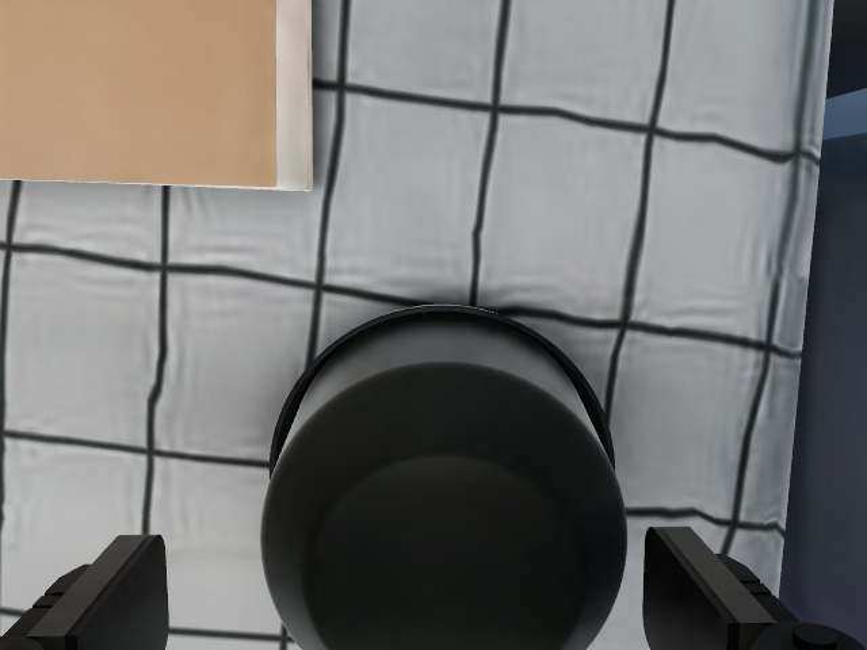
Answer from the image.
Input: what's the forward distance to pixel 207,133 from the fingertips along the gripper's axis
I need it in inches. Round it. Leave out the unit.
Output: 2
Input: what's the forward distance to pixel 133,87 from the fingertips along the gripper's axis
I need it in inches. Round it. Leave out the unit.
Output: 2
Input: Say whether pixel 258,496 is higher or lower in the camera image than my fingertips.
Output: higher
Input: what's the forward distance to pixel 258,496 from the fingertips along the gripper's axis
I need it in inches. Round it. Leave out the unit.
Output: 2
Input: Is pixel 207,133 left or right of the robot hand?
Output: left
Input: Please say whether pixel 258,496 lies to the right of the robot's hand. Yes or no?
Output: no
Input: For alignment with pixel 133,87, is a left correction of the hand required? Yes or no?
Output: yes
